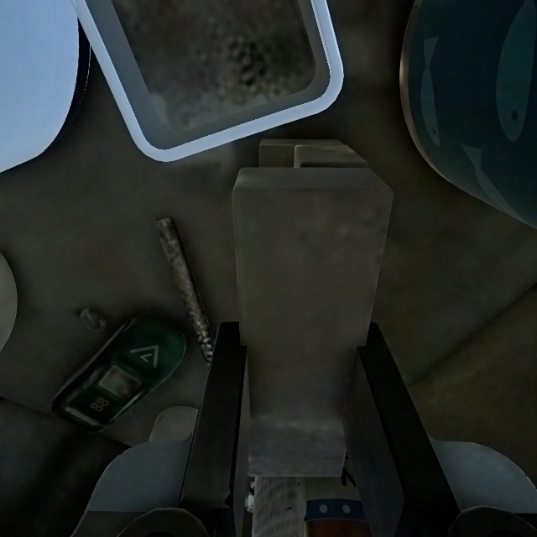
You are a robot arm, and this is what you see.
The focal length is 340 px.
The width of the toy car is 2.7 cm.
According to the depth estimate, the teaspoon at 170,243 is 12.1 cm from the camera.
